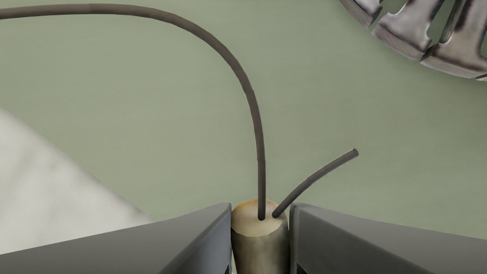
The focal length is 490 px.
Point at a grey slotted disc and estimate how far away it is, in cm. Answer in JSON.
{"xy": [413, 16], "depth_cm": 10.6}
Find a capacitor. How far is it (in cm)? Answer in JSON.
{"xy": [262, 236], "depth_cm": 8.9}
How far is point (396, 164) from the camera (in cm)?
15.7
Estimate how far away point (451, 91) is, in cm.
15.1
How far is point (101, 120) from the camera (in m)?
0.155
